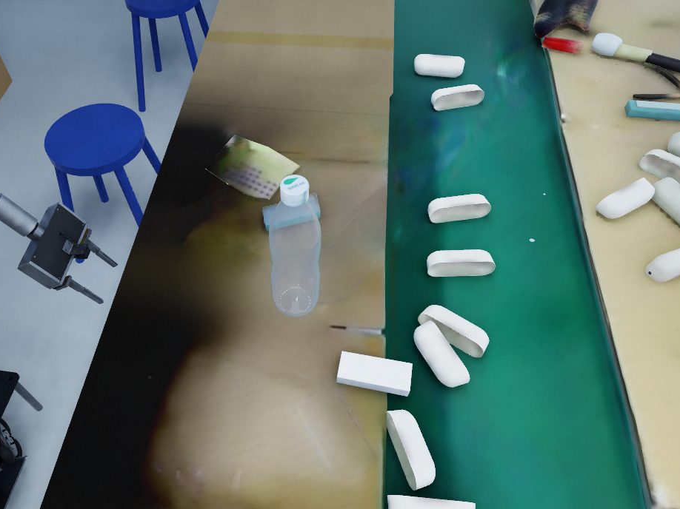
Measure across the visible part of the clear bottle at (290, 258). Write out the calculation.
Physical size: about 6.8 cm
Edge pixels: (271, 258), (319, 258)
Size in pixels = 319 - 271 = 48 px
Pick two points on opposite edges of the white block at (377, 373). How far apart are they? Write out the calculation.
Physical size: about 10.4 cm
Edge pixels: (339, 366), (410, 380)
Size in pixels = sqrt((410 - 339)^2 + (380 - 366)^2) = 72 px
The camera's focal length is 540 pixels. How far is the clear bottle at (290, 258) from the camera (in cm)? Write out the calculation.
Distance from the camera = focal length * physical size / size in pixels = 540 * 6.8 / 48 = 76.5 cm
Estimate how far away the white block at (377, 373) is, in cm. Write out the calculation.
Distance from the camera = focal length * physical size / size in pixels = 540 * 10.4 / 72 = 78.0 cm
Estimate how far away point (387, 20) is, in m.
1.347
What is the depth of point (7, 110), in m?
2.466
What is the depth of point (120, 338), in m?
0.871
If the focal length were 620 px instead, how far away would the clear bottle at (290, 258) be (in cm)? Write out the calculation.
Distance from the camera = focal length * physical size / size in pixels = 620 * 6.8 / 48 = 87.8 cm
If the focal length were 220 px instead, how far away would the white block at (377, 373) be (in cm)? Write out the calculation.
Distance from the camera = focal length * physical size / size in pixels = 220 * 10.4 / 72 = 31.8 cm
